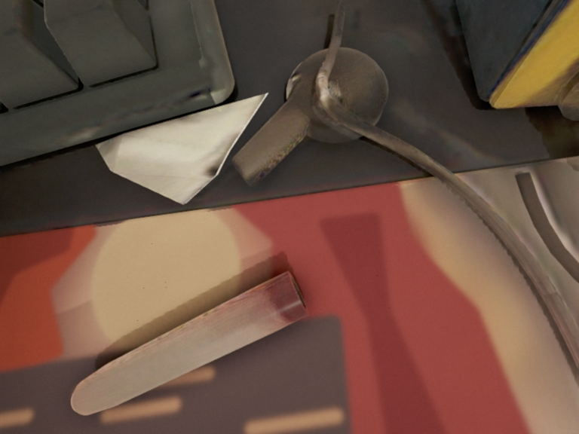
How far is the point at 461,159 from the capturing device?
0.075m

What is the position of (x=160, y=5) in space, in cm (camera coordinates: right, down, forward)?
(-3.3, -5.5, 6.6)

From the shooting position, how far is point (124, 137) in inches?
2.50

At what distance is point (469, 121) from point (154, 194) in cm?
10.0

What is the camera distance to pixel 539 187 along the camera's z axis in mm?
68

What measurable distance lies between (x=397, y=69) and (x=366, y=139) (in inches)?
1.11

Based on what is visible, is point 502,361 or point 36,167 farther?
point 36,167

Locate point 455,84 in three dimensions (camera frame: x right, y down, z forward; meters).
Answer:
(0.053, -0.042, 0.082)

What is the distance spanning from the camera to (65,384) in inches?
2.56

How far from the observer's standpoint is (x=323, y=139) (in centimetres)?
7.6

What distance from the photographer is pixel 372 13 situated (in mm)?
92

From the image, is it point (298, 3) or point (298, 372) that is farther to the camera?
point (298, 3)

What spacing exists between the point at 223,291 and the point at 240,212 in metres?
0.022

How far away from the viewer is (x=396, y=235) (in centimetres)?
6.8

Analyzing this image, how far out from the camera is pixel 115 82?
0.061 m

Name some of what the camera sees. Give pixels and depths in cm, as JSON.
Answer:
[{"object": "white folded paper scrap", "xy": [142, 160], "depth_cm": 6.4}]

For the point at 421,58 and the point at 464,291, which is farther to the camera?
the point at 421,58

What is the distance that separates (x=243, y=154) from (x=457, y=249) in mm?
63
